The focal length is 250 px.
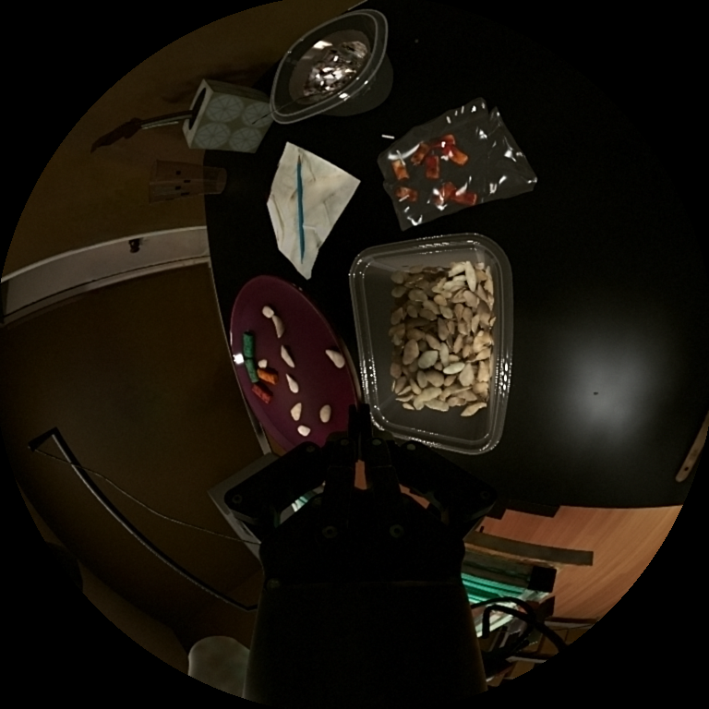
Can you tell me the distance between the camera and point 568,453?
191mm

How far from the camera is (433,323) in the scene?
0.728ft

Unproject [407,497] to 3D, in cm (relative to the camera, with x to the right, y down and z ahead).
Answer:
(2.5, 6.6, 10.1)

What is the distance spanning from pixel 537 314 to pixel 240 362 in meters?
0.322

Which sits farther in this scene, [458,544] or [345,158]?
[345,158]

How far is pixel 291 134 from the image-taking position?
275 mm

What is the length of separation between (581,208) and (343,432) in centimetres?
27.0

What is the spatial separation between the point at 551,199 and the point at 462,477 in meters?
0.234

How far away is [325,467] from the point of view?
0.407ft

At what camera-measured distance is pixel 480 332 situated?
20.1cm

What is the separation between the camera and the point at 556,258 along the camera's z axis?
158mm

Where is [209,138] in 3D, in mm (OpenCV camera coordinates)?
(-234, -349, 243)

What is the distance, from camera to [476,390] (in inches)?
8.58

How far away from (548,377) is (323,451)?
22.0 cm

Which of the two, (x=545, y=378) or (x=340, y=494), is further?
(x=545, y=378)

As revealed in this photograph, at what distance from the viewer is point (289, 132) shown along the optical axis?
27.5 cm

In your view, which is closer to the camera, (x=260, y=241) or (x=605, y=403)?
(x=605, y=403)
